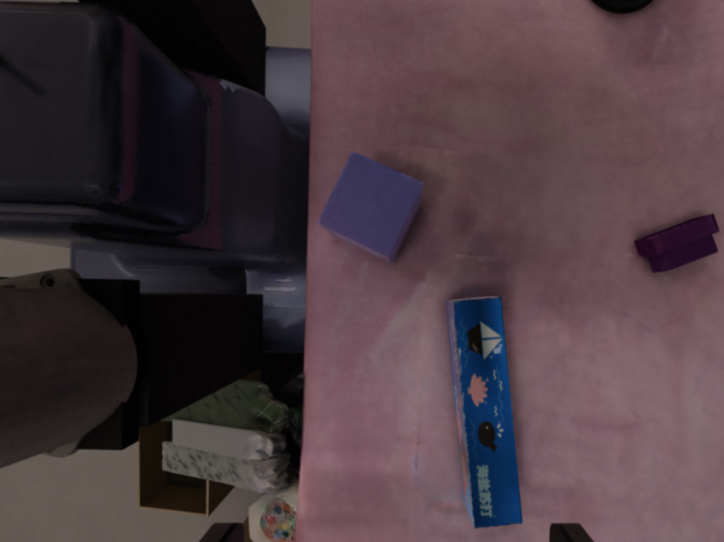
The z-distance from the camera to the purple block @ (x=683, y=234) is 34.7cm.
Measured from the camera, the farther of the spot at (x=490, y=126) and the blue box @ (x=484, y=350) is the spot at (x=490, y=126).
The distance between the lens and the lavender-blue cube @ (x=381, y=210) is 33.9cm.
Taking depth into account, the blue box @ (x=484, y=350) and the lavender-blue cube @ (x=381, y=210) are 15.4cm apart.
